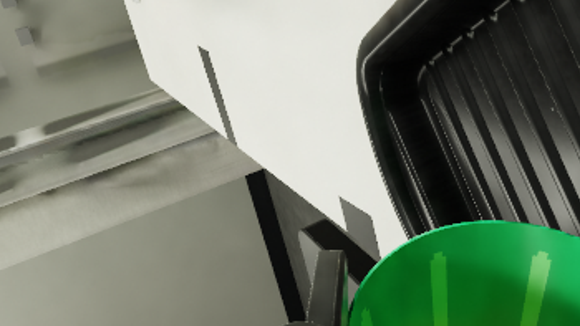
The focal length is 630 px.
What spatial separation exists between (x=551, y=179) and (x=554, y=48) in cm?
5.1

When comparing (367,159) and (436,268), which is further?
(367,159)

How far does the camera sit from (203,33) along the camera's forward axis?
68.3 centimetres

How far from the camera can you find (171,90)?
41.27 inches

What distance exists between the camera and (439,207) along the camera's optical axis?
28.4 cm

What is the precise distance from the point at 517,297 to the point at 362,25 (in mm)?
188

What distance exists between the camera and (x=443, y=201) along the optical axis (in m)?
0.284

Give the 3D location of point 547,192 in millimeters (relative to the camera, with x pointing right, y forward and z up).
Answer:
(97, 229, -11)

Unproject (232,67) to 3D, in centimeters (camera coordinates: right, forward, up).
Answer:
(-5.5, 61.5, 9.4)

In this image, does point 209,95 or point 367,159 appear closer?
point 367,159

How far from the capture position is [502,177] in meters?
0.251

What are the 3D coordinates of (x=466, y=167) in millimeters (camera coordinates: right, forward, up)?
(80, 277, -2)

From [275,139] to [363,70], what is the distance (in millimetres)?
294

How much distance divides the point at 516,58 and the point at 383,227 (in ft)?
0.658

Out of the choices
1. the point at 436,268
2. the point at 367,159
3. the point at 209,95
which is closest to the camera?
the point at 436,268

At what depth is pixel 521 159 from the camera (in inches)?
9.26

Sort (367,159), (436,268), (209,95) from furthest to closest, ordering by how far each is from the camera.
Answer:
(209,95) → (367,159) → (436,268)

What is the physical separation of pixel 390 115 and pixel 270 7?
0.641ft

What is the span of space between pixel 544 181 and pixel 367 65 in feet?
0.296

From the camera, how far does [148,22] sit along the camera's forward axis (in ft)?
3.322

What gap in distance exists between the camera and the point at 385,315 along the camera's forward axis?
172 mm

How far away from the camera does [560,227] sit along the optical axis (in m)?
0.229
